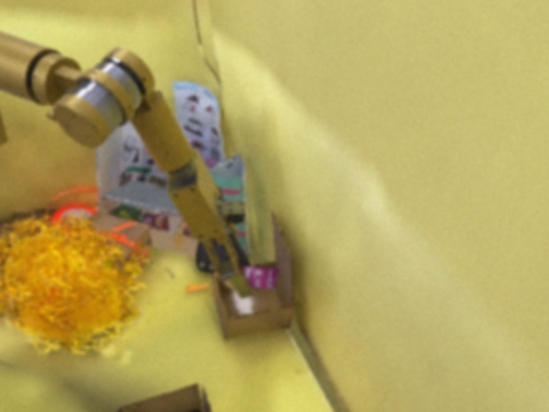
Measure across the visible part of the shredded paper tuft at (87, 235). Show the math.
Real span ≈ 10.0 cm
Endpoints: (68, 227), (123, 252)
Span in the image = √((123 - 68)² + (252 - 227)²) = 60 px
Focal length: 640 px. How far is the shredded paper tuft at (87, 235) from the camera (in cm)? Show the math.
Depth = focal length × real span / span in the image = 640 × 10.0 / 60 = 106.7 cm
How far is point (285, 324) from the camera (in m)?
1.02
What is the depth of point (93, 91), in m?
0.69
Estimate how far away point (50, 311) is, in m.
0.99
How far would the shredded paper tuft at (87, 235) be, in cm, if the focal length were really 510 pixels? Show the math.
Depth = focal length × real span / span in the image = 510 × 10.0 / 60 = 85.0 cm
